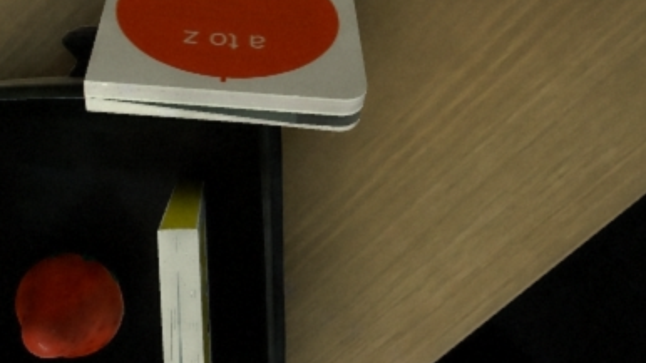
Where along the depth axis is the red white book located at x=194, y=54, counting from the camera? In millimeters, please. The red white book located at x=194, y=54 sits about 248mm away.
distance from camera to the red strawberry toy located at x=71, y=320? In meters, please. Roughly 0.278m.
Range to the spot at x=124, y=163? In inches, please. The camera is 12.3in from the spot at x=124, y=163.
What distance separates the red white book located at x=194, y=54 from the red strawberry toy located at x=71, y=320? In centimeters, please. Approximately 11.4cm.
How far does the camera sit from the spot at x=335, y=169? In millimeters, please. The camera is 336mm from the spot at x=335, y=169.
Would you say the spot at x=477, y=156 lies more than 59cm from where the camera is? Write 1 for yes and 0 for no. 0
